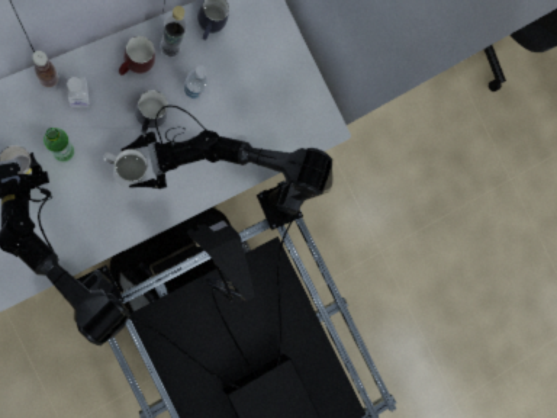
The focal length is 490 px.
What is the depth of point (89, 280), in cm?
129.5
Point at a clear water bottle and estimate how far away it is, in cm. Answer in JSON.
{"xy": [190, 89], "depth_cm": 140.2}
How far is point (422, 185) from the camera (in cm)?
239.8
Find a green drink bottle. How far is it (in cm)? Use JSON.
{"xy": [61, 145], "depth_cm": 124.0}
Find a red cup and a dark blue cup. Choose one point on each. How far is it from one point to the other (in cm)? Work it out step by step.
Red cup: at (142, 50), depth ≈ 147.5 cm
Dark blue cup: at (215, 10), depth ≈ 148.3 cm
Offset in the image plane ≈ 24.7 cm
Depth offset = 148.3 - 147.5 = 0.8 cm
Distance = √(offset in the image plane² + depth offset²) = √(24.7² + 0.8²) = 24.7 cm
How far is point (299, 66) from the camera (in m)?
1.56
